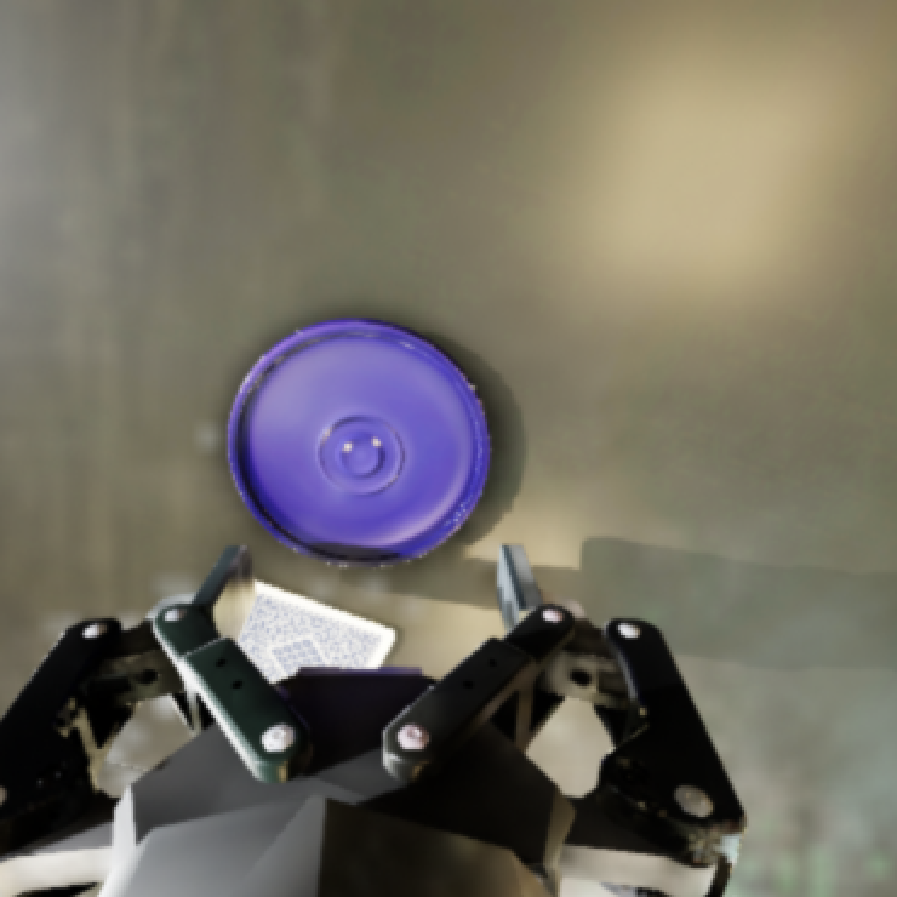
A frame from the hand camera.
- estimated width of the blue round lid @ (408, 425): 8.7 cm
- the blue round lid @ (408, 425) depth estimate: 18.2 cm
